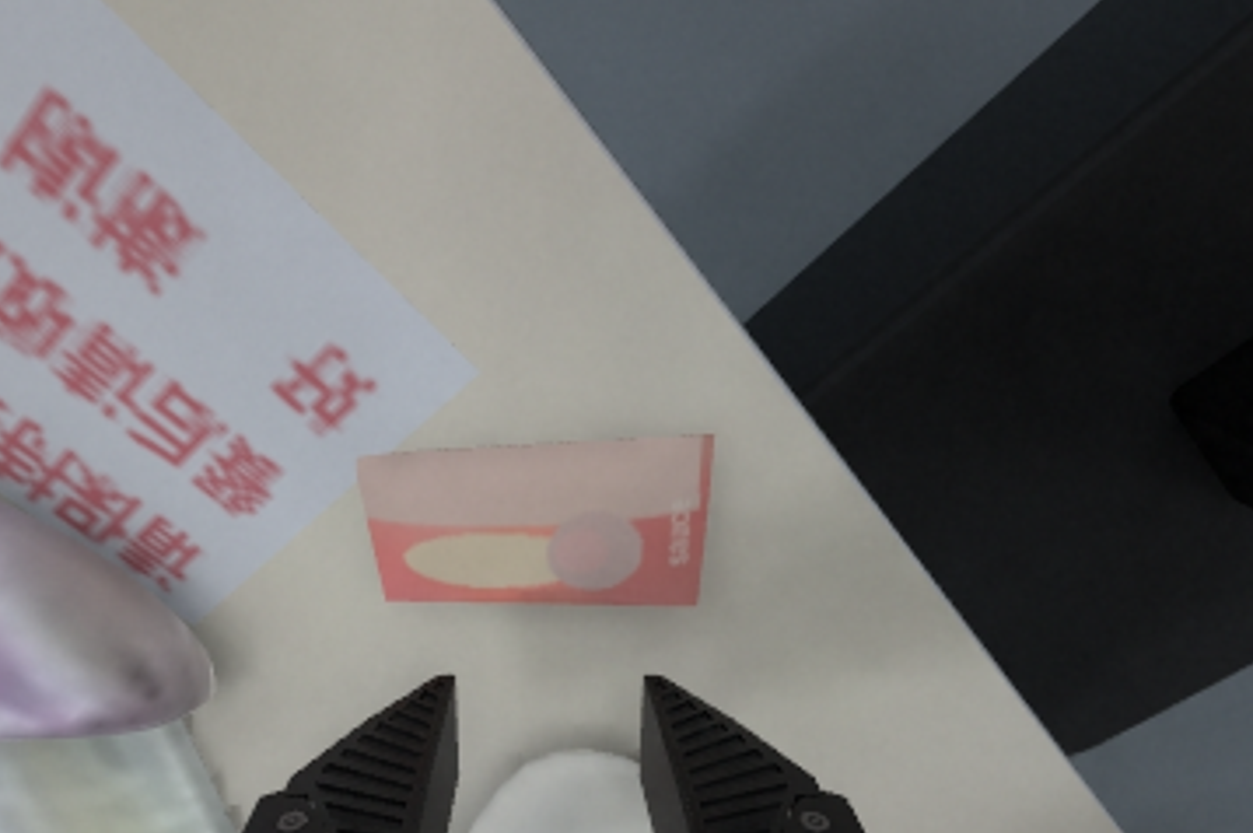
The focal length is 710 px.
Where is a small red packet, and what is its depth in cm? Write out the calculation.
Location: (635, 540)
Opposite edges: (367, 519), (706, 519)
Apparent size = 706 - 367 = 339 px
Real size ~ 7.8 cm
Distance from the camera = focal length * real size / apparent size = 710 * 7.8 / 339 = 16.3 cm
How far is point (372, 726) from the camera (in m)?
0.144
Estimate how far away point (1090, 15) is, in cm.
63.6
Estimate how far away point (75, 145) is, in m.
0.130
